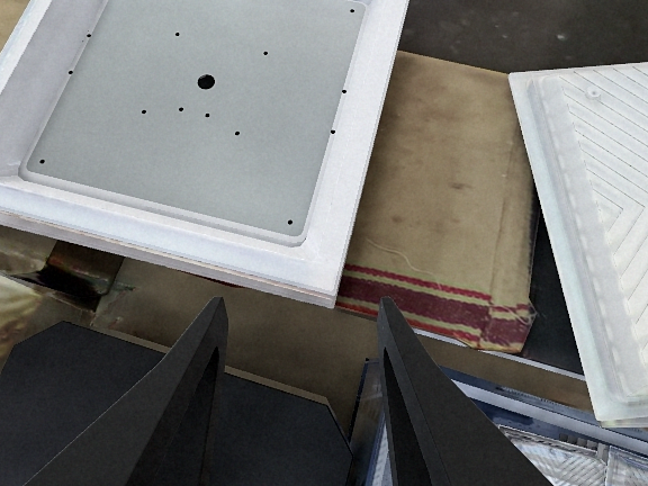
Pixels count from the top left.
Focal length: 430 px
Seen from the camera, of point (x=442, y=309) and point (x=62, y=338) the further one is point (x=62, y=338).
The camera sees point (x=93, y=262) at a depth of 90 centimetres.
In camera coordinates, point (x=134, y=354) has a depth of 72 centimetres.
The range from the camera to point (x=603, y=207) is 22 centimetres.
Measured point to point, point (x=134, y=354) and point (x=93, y=262) are 29 centimetres apart.
The picture puts point (x=57, y=144) at a depth of 23 centimetres.
Straight-line distance, point (x=57, y=144) to point (x=442, y=309): 23 centimetres.
Point (x=568, y=113) appears at a camera distance of 24 centimetres.
